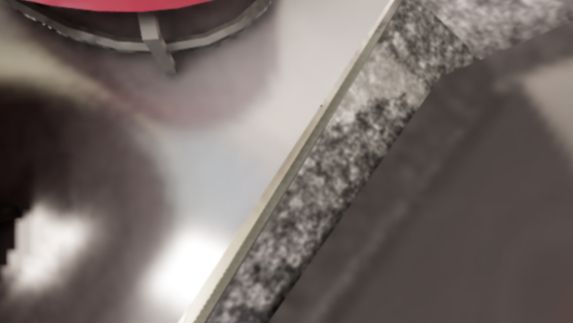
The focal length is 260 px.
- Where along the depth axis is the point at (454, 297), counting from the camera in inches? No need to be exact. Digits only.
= 3
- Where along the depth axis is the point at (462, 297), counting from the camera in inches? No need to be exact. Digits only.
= 3
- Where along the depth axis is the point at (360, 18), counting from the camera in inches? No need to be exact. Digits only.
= 7
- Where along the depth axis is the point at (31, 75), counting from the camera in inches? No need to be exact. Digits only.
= 6
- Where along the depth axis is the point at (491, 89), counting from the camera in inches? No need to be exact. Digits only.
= 5
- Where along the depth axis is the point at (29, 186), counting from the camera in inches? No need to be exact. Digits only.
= 6
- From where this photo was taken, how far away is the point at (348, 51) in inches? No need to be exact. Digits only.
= 7
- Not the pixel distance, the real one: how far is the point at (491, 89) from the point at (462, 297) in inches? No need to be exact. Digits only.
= 4
